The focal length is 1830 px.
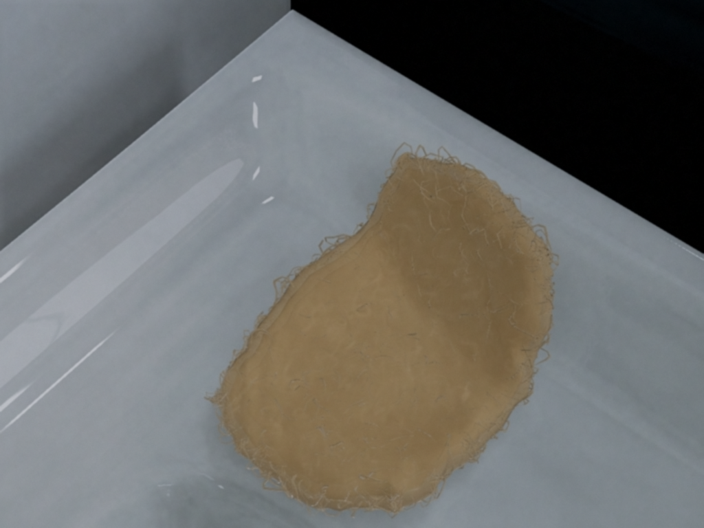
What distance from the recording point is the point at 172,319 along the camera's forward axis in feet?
1.59

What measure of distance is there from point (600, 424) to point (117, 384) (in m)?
0.12

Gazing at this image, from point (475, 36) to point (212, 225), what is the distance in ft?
0.58

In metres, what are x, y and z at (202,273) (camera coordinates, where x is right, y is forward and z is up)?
(-0.040, 0.493, -0.003)

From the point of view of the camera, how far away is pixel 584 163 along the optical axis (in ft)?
2.13

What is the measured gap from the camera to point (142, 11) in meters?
0.53

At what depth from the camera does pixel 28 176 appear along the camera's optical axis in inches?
20.96

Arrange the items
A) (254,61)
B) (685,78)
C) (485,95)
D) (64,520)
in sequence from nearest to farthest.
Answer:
1. (64,520)
2. (254,61)
3. (685,78)
4. (485,95)

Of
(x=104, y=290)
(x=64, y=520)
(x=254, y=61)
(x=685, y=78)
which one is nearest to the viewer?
(x=64, y=520)

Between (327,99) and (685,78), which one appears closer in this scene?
(327,99)

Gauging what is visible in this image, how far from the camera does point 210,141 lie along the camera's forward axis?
502 millimetres

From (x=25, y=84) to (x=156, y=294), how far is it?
72 mm

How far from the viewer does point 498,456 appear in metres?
0.46

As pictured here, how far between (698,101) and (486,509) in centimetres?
20.1

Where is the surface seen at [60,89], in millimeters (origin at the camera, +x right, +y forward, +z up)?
(-83, 522, 50)

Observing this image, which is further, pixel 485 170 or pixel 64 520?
pixel 485 170

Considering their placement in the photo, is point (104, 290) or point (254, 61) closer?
point (104, 290)

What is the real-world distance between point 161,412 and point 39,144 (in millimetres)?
101

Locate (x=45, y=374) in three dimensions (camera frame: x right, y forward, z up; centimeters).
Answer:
(-7.9, 47.0, -2.8)

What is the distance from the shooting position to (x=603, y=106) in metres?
0.63

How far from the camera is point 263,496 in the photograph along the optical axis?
459 mm

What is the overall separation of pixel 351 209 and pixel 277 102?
3.7 cm

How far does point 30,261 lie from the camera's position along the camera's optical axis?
47.2cm
